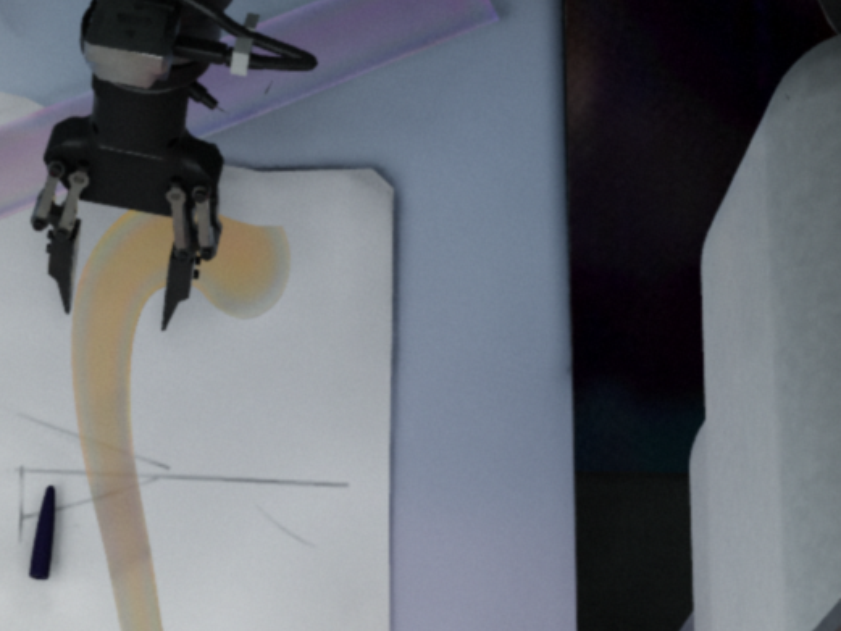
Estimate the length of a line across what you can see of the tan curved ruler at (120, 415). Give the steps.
Real size ≈ 23.4 cm
Edge pixels: (118, 621), (123, 214)
Apparent size = sqrt((123 - 118)^2 + (621 - 214)^2) = 407 px
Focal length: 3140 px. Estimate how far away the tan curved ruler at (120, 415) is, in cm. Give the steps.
Distance = focal length * real size / apparent size = 3140 * 23.4 / 407 = 180.5 cm
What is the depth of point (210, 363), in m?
1.752
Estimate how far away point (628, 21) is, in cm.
264.3
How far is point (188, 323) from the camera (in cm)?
175.8
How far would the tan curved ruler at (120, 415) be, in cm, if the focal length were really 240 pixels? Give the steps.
Distance = focal length * real size / apparent size = 240 * 23.4 / 407 = 13.8 cm
